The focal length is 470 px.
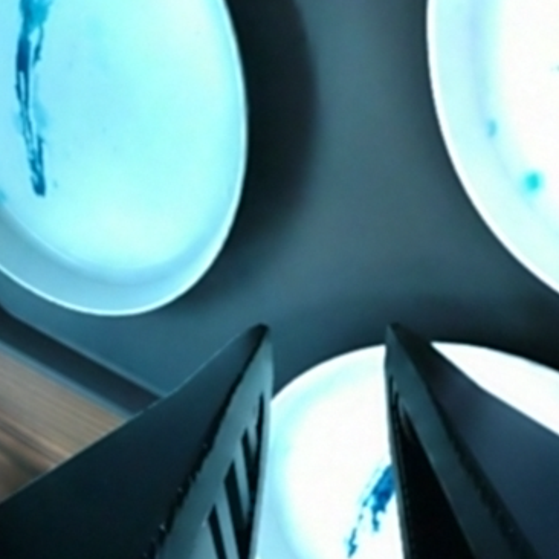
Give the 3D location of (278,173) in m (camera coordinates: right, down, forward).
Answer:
(0.001, -0.042, 0.187)

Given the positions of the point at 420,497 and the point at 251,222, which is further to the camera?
the point at 251,222

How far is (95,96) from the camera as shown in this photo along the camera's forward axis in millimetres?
202

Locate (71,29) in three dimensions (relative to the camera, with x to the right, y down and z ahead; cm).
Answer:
(-8.0, -9.8, 19.5)

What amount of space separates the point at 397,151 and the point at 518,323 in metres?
0.078

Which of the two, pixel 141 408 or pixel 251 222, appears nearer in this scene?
pixel 251 222

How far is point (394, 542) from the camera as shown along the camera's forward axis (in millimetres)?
215

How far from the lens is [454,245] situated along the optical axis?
0.167 m

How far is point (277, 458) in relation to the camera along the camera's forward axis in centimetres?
22.7

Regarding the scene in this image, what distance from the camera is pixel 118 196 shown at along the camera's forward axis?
21.9 cm

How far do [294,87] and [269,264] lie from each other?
7.3 cm

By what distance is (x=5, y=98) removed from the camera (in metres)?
0.225

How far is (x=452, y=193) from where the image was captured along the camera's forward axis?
0.160 m

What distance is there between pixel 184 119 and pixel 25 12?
3.11 inches

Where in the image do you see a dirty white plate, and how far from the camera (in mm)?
[57, 148], 223 mm

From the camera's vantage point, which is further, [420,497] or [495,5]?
[495,5]

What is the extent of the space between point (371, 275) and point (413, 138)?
55 mm

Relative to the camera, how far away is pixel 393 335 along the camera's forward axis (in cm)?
8.9
